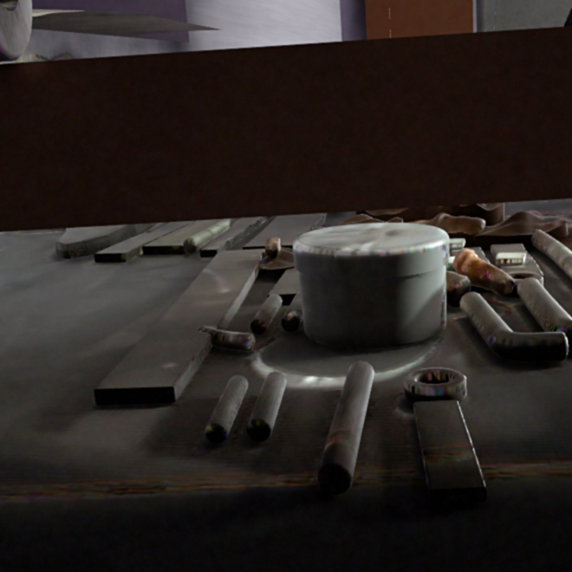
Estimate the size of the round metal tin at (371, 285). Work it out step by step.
Physical span ≈ 5.0 cm
Opposite edges: (299, 285), (446, 285)
Apparent span = 446 − 299 = 147 px
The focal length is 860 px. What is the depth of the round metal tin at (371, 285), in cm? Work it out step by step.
Depth = focal length × physical span ÷ apparent span = 860 × 5.0 ÷ 147 = 29.3 cm
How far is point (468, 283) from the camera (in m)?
0.33
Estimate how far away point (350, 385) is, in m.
0.23
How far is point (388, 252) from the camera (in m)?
0.28
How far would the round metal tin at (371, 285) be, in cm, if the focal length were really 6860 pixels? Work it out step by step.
Depth = focal length × physical span ÷ apparent span = 6860 × 5.0 ÷ 147 = 233.3 cm
